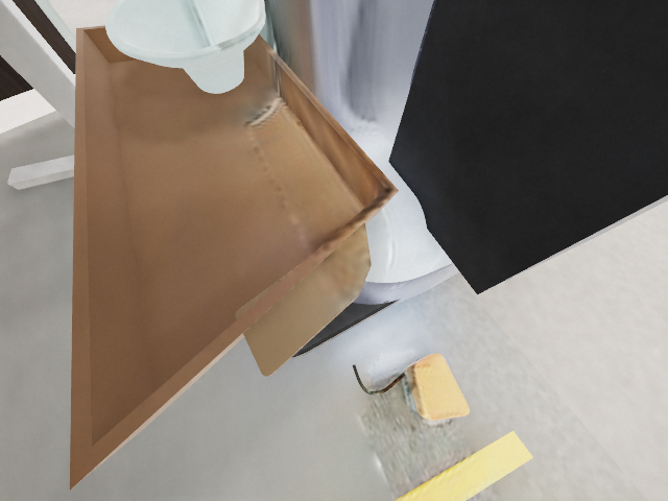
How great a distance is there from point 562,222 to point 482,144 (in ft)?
0.186

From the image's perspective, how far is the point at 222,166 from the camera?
0.650 ft

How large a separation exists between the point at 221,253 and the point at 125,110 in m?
0.219

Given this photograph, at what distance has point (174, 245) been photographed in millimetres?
159

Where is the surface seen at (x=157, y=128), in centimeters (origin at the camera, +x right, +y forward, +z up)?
(-17.5, 22.1, 12.1)

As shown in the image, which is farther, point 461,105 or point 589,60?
point 461,105

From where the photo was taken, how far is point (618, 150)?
0.081m

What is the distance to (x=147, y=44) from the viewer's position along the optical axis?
0.211m

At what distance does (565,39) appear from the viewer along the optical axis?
8.4 cm

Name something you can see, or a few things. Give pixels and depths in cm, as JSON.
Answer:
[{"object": "pale orange block", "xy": [445, 392], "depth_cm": 41.6}, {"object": "brown tray", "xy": [282, 253], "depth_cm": 15.8}]

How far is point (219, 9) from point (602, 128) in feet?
1.300

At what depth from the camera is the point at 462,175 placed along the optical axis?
0.145 m

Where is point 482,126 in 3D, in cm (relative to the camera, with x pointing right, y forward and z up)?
(8.2, 12.3, 6.8)

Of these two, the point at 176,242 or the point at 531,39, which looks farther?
the point at 176,242

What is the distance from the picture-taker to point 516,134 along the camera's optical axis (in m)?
0.110

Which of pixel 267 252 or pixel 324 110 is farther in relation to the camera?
pixel 324 110

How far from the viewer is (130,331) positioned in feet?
0.404

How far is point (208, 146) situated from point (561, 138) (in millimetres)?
249
